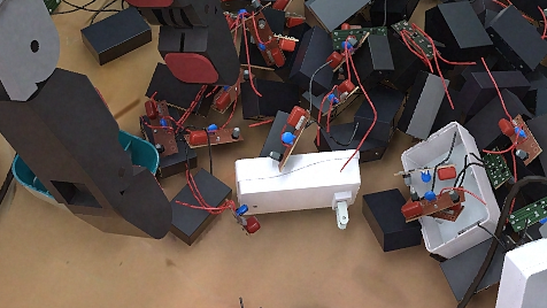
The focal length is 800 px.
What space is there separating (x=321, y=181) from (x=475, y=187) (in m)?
0.114

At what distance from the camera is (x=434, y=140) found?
58.6 centimetres

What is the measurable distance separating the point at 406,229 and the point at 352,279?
0.182 feet

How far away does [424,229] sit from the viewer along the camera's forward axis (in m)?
0.558

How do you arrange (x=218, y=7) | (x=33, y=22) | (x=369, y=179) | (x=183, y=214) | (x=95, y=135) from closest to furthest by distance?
(x=33, y=22)
(x=95, y=135)
(x=218, y=7)
(x=183, y=214)
(x=369, y=179)

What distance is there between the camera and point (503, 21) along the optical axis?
1.971ft

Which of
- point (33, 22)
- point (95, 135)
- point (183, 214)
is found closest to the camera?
point (33, 22)

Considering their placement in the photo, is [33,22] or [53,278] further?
[53,278]

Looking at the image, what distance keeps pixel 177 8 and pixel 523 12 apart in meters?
0.315

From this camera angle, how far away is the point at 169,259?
57.2cm

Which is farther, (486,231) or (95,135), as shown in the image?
(486,231)

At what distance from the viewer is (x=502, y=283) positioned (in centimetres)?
51.9

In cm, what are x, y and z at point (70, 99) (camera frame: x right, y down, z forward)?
(-10.2, -2.8, 40.9)

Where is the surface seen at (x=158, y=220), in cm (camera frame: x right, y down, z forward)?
(-6.9, 4.0, 48.9)

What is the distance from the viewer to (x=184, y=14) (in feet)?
1.706

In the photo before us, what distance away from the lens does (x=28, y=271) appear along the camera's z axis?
56.1 cm

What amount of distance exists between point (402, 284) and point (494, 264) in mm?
70

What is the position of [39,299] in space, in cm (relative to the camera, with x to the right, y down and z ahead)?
(-15.6, 9.7, 55.3)

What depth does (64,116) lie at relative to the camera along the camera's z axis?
40.6 cm

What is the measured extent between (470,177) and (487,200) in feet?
0.133

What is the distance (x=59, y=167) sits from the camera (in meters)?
0.431

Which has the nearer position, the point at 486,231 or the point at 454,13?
the point at 486,231

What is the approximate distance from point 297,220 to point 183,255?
86 mm
